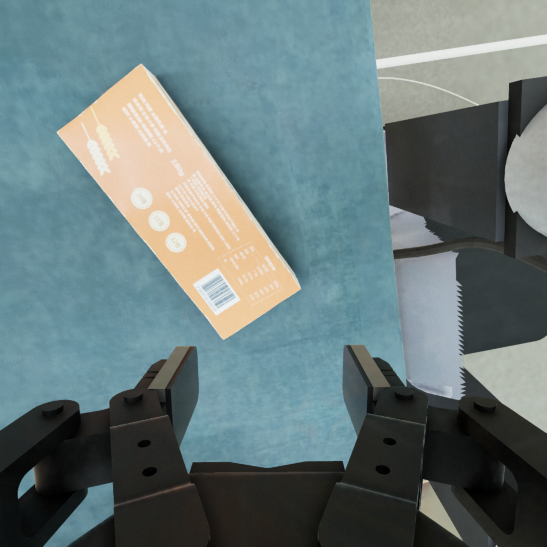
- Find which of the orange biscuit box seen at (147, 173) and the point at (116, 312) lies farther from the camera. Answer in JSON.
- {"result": "point at (116, 312)"}
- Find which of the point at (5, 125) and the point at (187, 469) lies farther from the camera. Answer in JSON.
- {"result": "point at (187, 469)"}
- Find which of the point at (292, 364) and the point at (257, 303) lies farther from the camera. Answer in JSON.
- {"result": "point at (292, 364)"}
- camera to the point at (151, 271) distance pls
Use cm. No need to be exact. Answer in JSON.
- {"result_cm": 41}
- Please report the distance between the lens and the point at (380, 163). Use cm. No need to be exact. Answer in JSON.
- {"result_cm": 40}
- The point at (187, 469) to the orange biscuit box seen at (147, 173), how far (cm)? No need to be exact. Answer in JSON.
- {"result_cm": 35}
